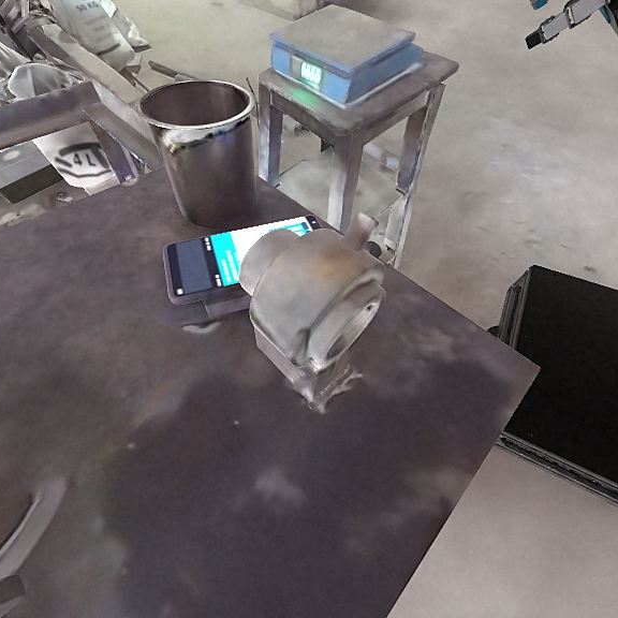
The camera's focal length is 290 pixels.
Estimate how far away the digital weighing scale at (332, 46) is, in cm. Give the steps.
Real size: about 27.1 cm
Edges: (275, 30), (394, 73)
Size in the image = sqrt((394 - 275)^2 + (73 - 30)^2) = 127 px
Depth = focal length * real size / size in the image = 290 * 27.1 / 127 = 61.9 cm
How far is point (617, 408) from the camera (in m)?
0.662
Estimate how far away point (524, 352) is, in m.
0.739
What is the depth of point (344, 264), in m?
0.148
